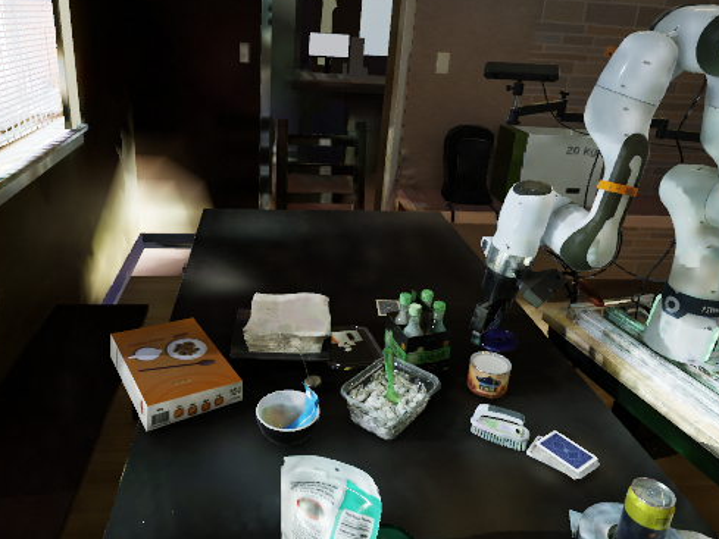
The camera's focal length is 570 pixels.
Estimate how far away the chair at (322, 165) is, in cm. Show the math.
Real size ~ 40.2 cm
Endpoints: (276, 164), (365, 166)
Size in pixels = sqrt((365 - 276)**2 + (166 - 164)**2) = 89 px
Distance from the camera = focal length * real size / size in pixels = 570 * 40.2 / 89 = 257.5 cm
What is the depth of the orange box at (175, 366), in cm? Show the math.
Real size ~ 20.0 cm
Endpoints: (123, 384), (219, 352)
Size in pixels = sqrt((219 - 123)**2 + (384 - 352)**2) = 101 px
Distance from the camera = focal length * real size / size in pixels = 570 * 20.0 / 101 = 112.9 cm
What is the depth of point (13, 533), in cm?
116.7
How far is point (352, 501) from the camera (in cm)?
73.0
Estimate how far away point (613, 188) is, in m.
0.985
